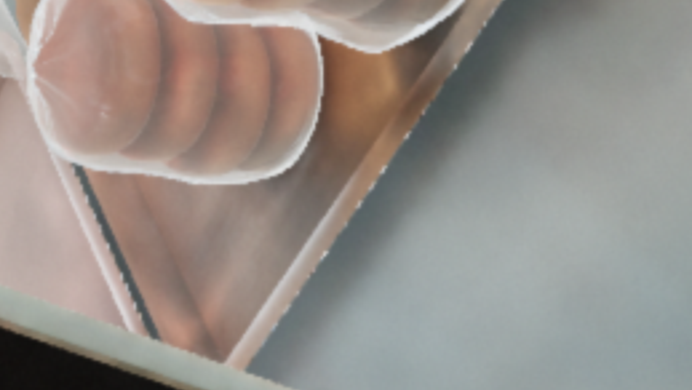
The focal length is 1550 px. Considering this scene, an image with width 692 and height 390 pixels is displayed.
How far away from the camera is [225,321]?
712 millimetres

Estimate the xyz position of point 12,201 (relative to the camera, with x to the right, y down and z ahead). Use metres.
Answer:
(-0.194, 0.003, 0.886)

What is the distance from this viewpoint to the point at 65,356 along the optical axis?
12.5 cm

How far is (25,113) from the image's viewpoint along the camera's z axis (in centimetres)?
87.8

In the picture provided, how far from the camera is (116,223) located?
0.767 metres

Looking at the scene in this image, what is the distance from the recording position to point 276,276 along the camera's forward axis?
0.683 metres

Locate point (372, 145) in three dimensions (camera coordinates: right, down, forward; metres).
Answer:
(0.011, -0.020, 0.637)

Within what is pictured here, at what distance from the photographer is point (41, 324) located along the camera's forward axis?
0.125 m

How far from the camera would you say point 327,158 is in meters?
0.660

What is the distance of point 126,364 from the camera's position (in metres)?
0.127

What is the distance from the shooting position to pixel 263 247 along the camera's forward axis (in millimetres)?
692

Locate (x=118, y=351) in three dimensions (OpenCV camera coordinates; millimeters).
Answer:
(-19, 13, 127)
